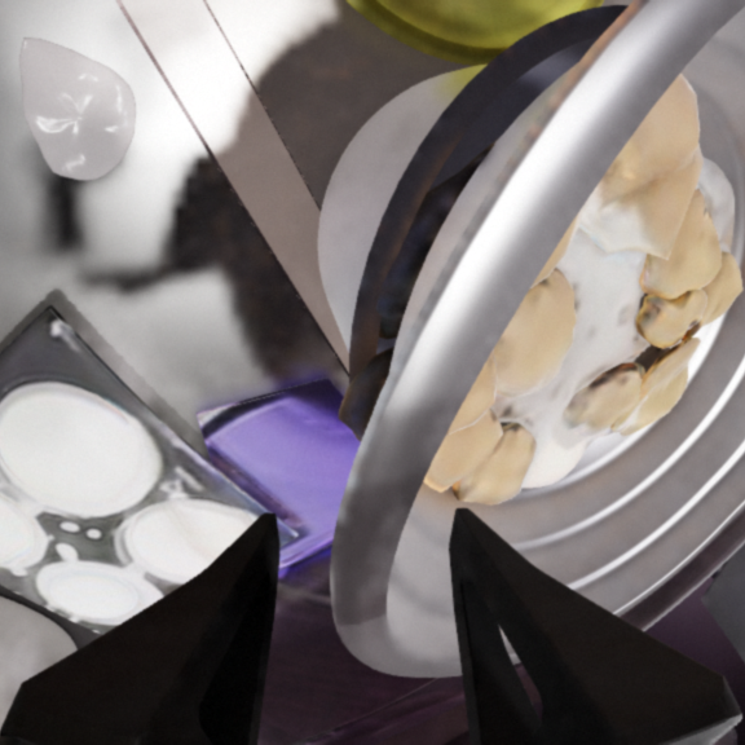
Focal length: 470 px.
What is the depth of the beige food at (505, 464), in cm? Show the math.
Real span ≈ 5.0 cm
Opposite edges: (474, 501), (532, 434)
Span in the image = sqrt((532 - 474)^2 + (501 - 434)^2) = 89 px
Distance = focal length * real span / span in the image = 470 * 5.0 / 89 = 26.4 cm
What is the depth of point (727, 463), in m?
0.26
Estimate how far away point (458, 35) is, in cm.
24.5
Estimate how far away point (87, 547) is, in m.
0.34
